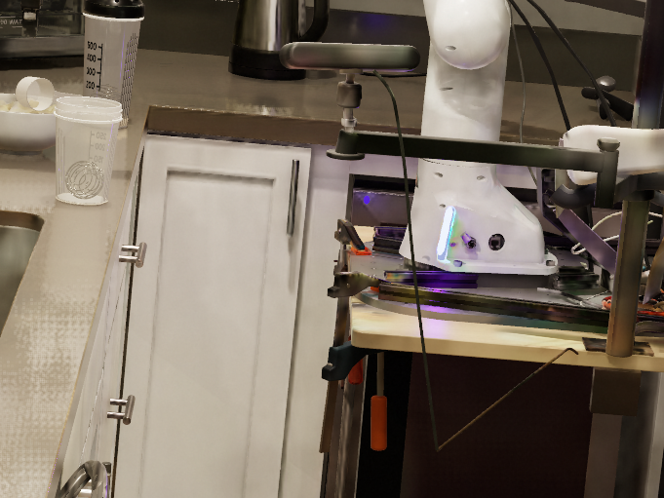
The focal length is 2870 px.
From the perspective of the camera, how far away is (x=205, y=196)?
470.9 cm

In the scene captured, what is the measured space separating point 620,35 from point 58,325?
234.3cm

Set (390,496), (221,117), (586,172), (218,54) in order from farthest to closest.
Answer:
(218,54) → (221,117) → (390,496) → (586,172)

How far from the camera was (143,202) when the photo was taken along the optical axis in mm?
4702

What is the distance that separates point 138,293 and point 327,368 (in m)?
0.905

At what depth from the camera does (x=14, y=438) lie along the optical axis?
2.705 m

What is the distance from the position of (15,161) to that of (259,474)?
941 mm

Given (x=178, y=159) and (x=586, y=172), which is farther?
(x=178, y=159)

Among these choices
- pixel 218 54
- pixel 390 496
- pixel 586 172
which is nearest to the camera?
pixel 586 172

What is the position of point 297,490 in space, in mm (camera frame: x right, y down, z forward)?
(-57, 406, 4832)

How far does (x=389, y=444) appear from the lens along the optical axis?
4.137m

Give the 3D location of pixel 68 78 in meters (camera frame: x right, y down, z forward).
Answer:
(-0.447, -0.289, 4.859)

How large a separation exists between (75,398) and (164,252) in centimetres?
181.8

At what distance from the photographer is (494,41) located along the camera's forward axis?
388.4 centimetres

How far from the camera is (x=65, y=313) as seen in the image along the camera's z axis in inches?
126.41

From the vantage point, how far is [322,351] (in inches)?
188.26

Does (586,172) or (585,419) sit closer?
(586,172)

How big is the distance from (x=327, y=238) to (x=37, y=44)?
61.7 cm

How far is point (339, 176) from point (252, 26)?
17.60 inches

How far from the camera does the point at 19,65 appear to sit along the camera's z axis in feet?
16.231

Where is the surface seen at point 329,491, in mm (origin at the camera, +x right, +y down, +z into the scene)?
(-5, 407, 4819)

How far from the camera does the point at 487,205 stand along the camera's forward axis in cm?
399.7

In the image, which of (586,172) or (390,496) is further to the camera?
(390,496)
